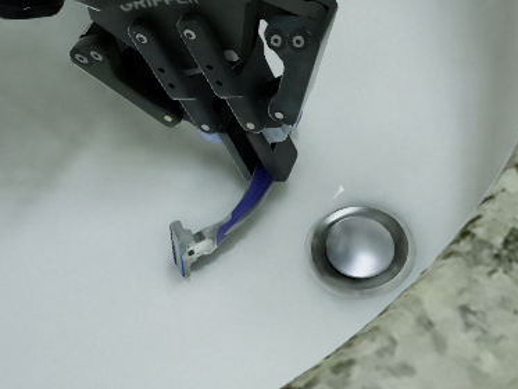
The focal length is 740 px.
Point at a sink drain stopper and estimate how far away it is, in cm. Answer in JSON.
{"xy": [343, 246], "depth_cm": 38.6}
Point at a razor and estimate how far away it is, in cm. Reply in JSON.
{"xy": [210, 241], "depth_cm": 35.2}
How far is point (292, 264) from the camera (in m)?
0.386
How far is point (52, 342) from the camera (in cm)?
33.2
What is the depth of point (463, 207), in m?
0.401
